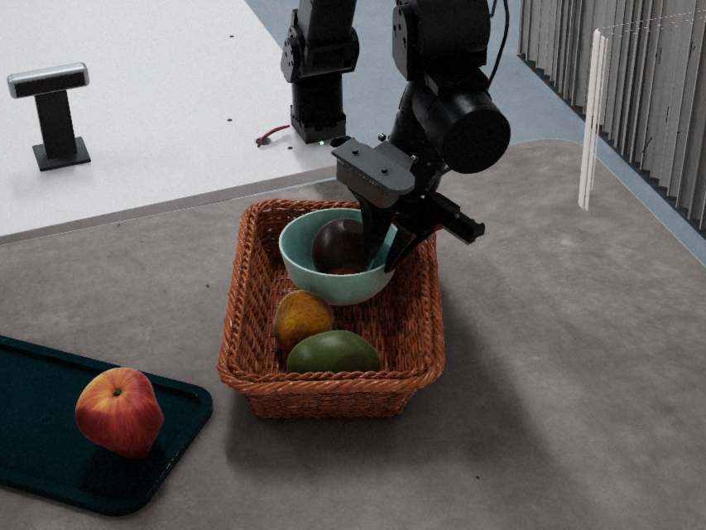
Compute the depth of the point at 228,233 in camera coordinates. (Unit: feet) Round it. 4 ft
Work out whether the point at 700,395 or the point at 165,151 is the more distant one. the point at 165,151
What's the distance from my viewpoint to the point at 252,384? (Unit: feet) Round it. 3 ft
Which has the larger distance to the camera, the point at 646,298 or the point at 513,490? the point at 646,298
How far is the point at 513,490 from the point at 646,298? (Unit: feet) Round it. 1 ft
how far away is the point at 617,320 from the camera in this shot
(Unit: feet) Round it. 4 ft
